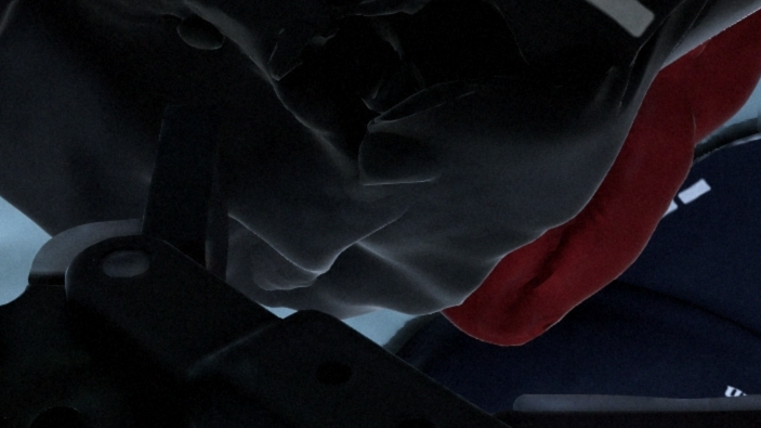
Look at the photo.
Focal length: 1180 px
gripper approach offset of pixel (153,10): 63 millimeters
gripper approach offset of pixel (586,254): 85 millimeters
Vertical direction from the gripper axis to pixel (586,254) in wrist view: Down
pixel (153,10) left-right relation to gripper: Left
